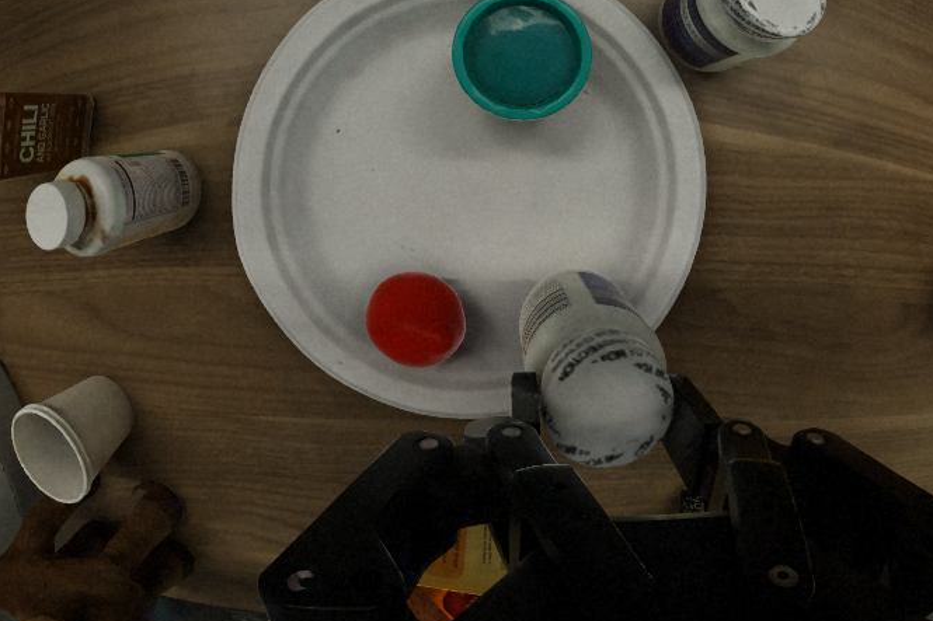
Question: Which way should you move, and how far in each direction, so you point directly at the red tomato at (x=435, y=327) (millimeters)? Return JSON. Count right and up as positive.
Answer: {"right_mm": -58, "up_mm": 5}

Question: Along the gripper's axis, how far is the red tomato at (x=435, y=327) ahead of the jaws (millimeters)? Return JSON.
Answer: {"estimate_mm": 60}

